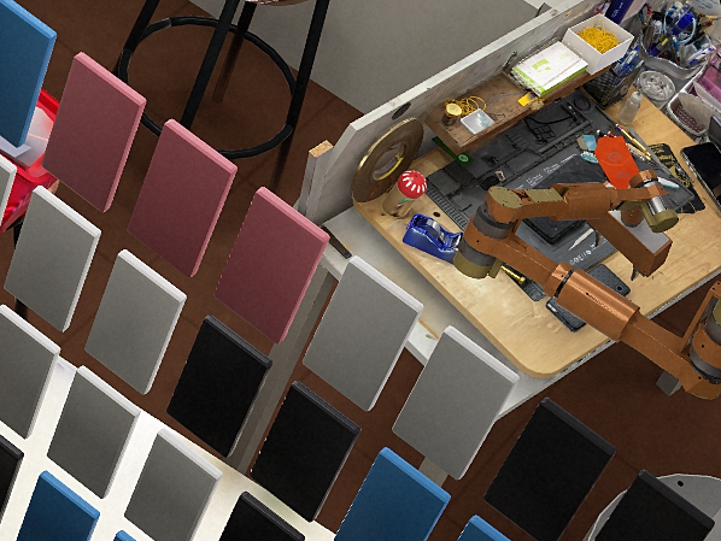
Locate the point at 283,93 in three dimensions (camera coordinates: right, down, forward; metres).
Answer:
(-0.171, -0.396, 5.790)

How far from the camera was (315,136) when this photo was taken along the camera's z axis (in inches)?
225.82

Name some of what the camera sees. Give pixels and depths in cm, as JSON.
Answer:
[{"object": "grey silicone mat", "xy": [508, 152], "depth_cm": 474.4}, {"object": "small plastic box", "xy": [476, 125], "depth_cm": 456.3}, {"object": "black mesh pen holder", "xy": [614, 83], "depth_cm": 484.9}, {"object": "blue tape dispenser", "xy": [441, 242], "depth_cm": 455.3}]

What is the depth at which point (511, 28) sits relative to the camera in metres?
5.458

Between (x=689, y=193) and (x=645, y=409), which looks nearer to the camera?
(x=689, y=193)

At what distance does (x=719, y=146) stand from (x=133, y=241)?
1.263 metres

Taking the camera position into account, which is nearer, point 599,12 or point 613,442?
point 599,12

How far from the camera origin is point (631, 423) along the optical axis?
18.013ft

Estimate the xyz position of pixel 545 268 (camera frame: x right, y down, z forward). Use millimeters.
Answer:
(287, -4, 4016)

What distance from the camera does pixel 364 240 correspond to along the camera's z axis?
4.611 m

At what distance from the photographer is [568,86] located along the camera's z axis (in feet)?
15.437

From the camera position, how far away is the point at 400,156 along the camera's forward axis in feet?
14.975

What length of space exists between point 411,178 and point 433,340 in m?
0.284

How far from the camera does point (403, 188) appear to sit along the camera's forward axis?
4.518 metres

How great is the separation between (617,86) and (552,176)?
0.256 meters

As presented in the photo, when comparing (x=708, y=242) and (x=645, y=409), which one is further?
(x=645, y=409)

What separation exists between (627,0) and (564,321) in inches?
25.75

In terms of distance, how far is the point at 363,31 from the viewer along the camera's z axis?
18.616ft
